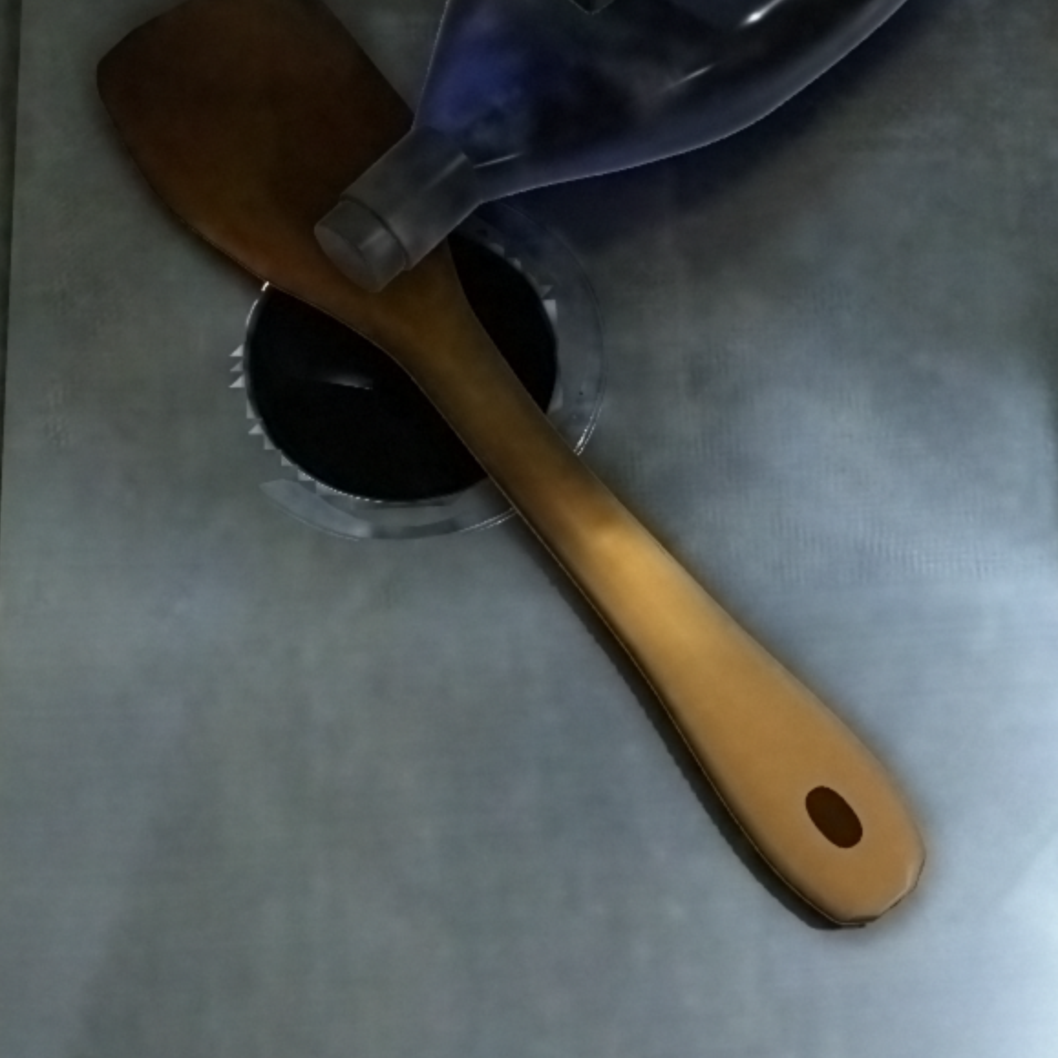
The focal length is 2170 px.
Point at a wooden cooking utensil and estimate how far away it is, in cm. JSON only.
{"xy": [207, 128], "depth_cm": 63.3}
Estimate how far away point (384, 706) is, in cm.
57.4
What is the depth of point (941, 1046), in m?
0.545
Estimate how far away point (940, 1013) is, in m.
0.549
